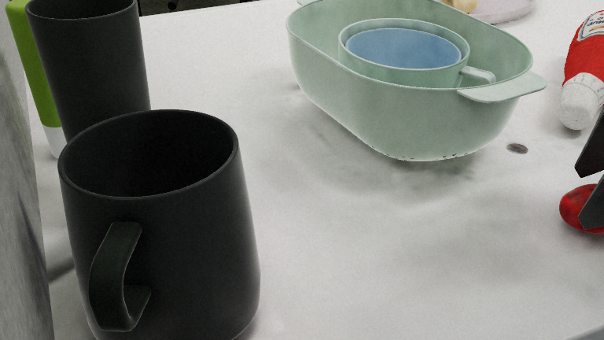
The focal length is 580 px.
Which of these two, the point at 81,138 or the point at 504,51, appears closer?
the point at 81,138

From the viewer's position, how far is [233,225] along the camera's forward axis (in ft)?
1.11

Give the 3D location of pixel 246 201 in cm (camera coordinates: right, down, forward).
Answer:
(-3.4, 1.9, 35.4)

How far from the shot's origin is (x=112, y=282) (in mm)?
274

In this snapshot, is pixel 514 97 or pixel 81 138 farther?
pixel 514 97

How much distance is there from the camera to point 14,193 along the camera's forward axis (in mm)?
375

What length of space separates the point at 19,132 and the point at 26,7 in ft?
0.44

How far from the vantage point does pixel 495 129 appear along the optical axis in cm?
50.5

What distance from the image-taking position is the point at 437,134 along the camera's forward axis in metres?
0.49

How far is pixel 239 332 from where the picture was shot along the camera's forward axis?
374mm

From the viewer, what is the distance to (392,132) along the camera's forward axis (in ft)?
1.64

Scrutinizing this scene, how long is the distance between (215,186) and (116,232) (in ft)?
0.18

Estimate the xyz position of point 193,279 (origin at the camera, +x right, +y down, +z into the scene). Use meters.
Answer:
(-0.062, 0.062, 0.331)

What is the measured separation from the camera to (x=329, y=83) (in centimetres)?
53.6

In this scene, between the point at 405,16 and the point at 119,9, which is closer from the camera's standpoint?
the point at 119,9

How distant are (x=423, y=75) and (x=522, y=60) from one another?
0.329ft

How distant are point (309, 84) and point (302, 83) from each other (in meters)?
0.02
